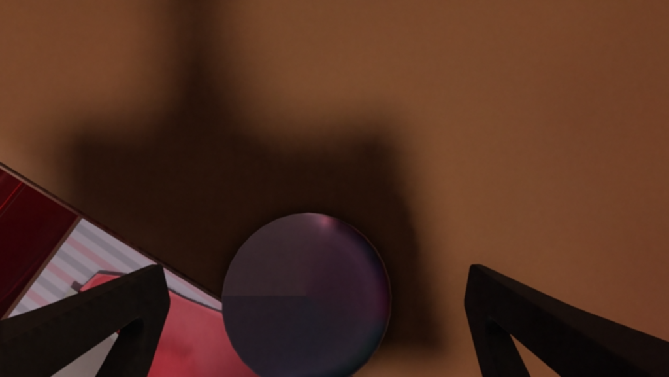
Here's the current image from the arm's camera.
To line the gripper up with the point at [450, 150], it needs to move 2 in right.
In this image, the point at [592, 176] sits on the gripper's right.
Straight-line range from the fingertips to the point at [600, 146]: 5 in.
Along the camera's viewing axis, the small round disc is 5 in out.
The fingertips would draw even with the point at [592, 176] after a forward move of 2 in.
The axial distance from the jaws to the point at [450, 150] is 2 in.
